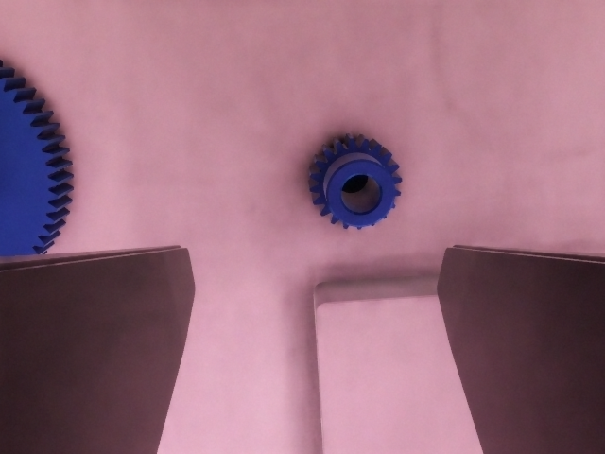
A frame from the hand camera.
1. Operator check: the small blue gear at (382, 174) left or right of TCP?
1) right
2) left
1
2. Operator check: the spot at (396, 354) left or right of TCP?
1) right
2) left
1
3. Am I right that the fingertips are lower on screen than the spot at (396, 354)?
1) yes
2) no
2
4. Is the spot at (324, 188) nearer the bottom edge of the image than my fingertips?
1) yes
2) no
2
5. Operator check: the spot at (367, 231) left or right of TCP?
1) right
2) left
1
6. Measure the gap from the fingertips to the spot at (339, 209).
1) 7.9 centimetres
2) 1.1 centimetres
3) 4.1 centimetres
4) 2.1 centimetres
4
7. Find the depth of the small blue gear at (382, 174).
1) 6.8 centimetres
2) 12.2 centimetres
2
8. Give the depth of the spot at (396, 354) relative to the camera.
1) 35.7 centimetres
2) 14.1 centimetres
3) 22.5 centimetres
2
